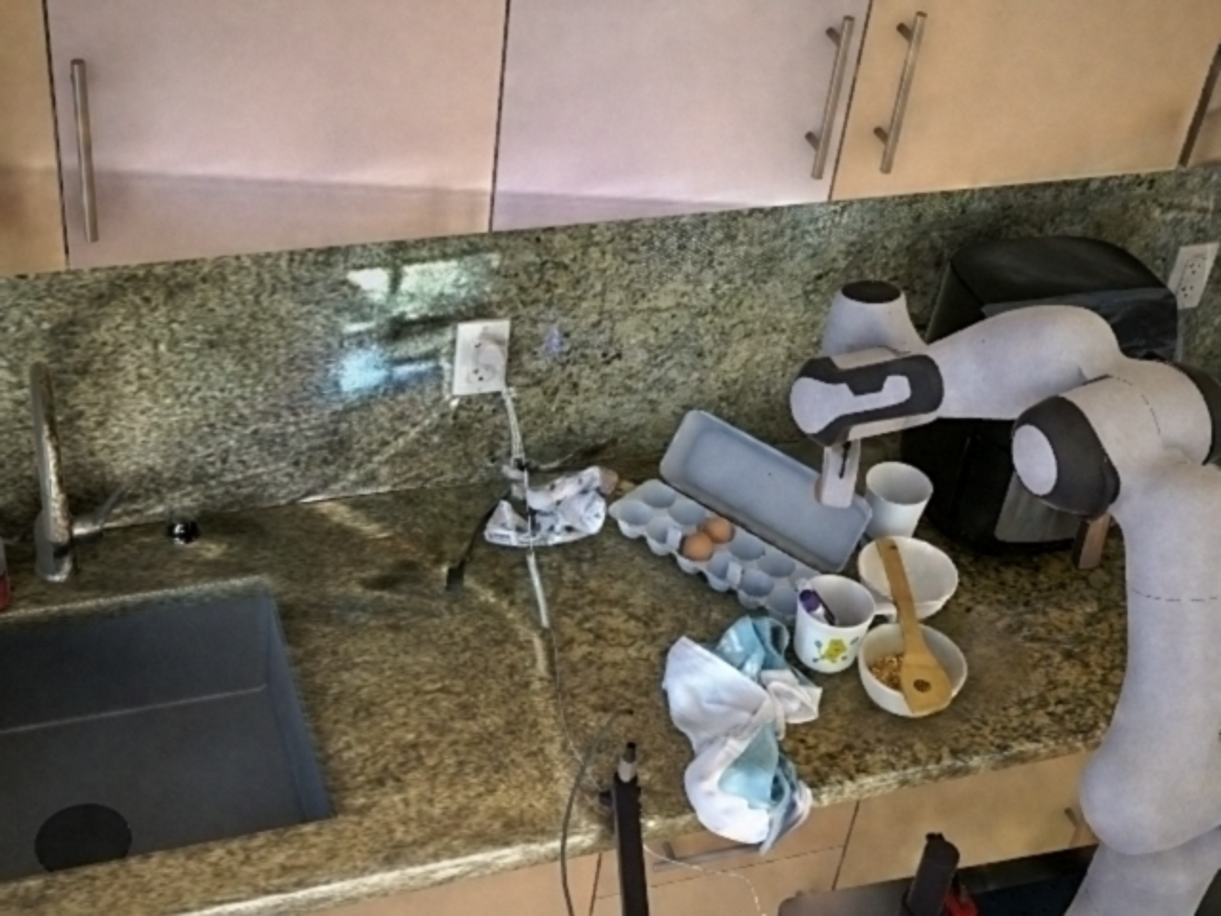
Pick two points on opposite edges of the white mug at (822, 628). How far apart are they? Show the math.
True size ≈ 11.8 cm
Opposite edges: (796, 654), (865, 588)
Size in pixels = sqrt((865 - 796)^2 + (654 - 588)^2) = 95 px
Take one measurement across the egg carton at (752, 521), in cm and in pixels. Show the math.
True size ≈ 28.6 cm
Opposite edges: (660, 468), (839, 572)
Size in pixels = sqrt((839 - 660)^2 + (572 - 468)^2) = 207 px
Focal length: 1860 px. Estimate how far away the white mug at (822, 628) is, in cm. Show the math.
Distance from the camera = focal length * true size / size in pixels = 1860 * 11.8 / 95 = 231.0 cm
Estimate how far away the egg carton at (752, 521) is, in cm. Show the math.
Distance from the camera = focal length * true size / size in pixels = 1860 * 28.6 / 207 = 257.0 cm
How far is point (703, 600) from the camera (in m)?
2.362
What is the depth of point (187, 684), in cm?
238.4
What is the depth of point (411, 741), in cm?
212.5
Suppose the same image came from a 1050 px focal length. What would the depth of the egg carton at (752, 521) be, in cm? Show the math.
Distance from the camera = focal length * true size / size in pixels = 1050 * 28.6 / 207 = 145.1 cm
